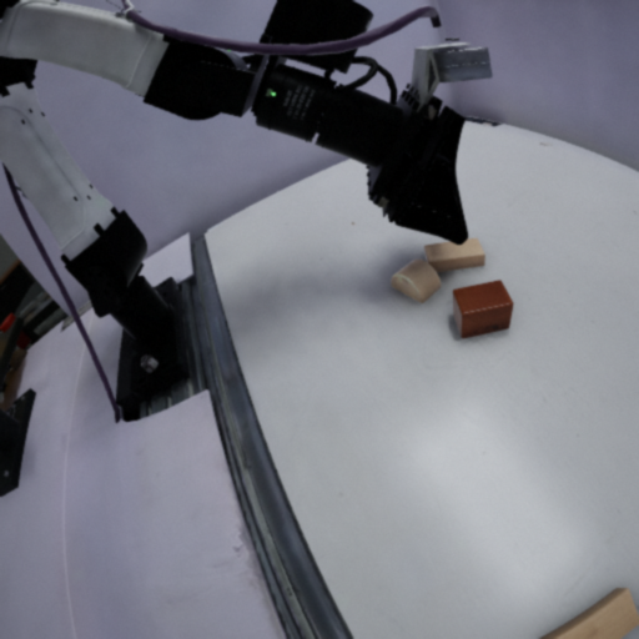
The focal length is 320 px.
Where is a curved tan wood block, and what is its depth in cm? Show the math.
Pixel: (428, 281)
Edges: (403, 267), (431, 296)
Apparent size = √((431 - 403)² + (296 - 267)²) = 40 px
Real size ≈ 3.9 cm
Distance = focal length × real size / apparent size = 320 × 3.9 / 40 = 31.2 cm
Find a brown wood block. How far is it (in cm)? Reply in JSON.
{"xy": [468, 302], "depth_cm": 23.9}
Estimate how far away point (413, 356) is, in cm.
26.1
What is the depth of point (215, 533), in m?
0.20
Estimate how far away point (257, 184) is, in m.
0.63
